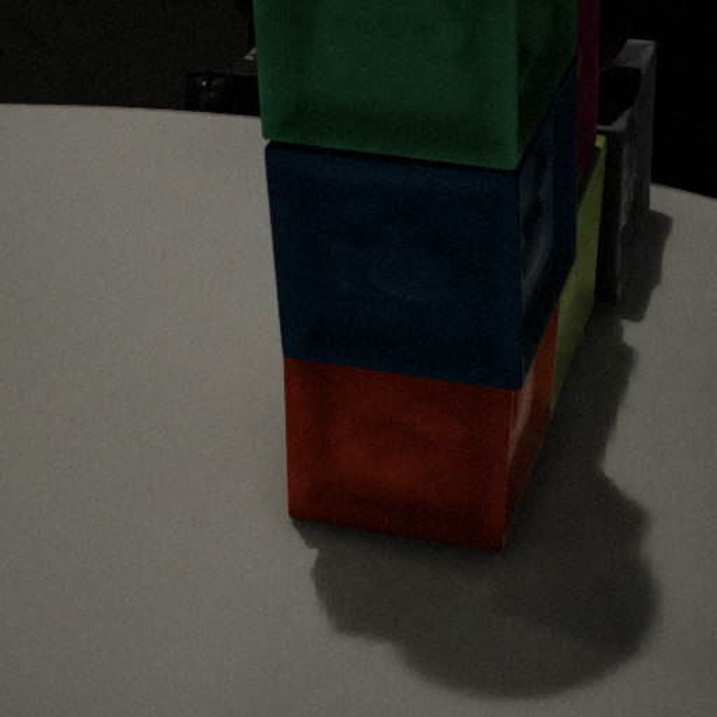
Give the depth of point <63, 171> relative to the camera. Report lengths in inches. 24.8
I'd like the distance from the camera to point <128, 123>. Report lengths in inches. 25.7
Please tell me whether point <398, 87> or point <534, 371> is farther from the camera. point <534, 371>
